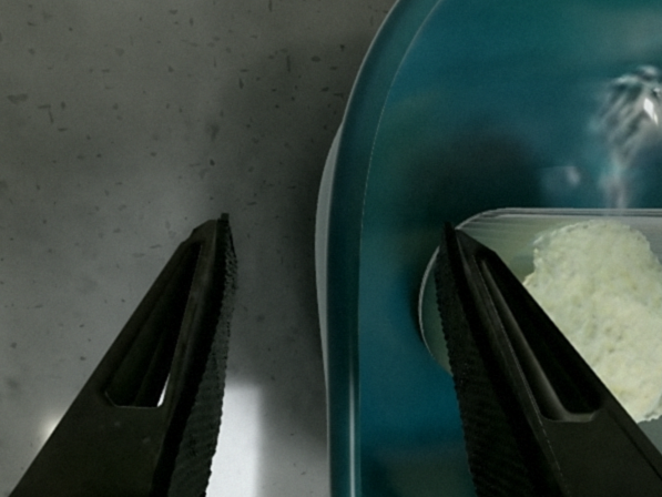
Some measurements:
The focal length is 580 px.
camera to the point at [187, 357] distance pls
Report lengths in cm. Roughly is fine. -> The point at [187, 357] sits about 9 cm away.
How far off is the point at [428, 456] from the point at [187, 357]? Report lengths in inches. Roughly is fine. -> It comes to 6 in.
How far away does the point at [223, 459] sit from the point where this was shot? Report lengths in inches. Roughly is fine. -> Close to 8 in.
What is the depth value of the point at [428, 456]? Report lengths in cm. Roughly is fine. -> It's 23 cm away.
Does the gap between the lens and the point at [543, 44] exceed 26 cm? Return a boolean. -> False
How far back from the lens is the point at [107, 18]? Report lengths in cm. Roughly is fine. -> It's roughly 17 cm from the lens.
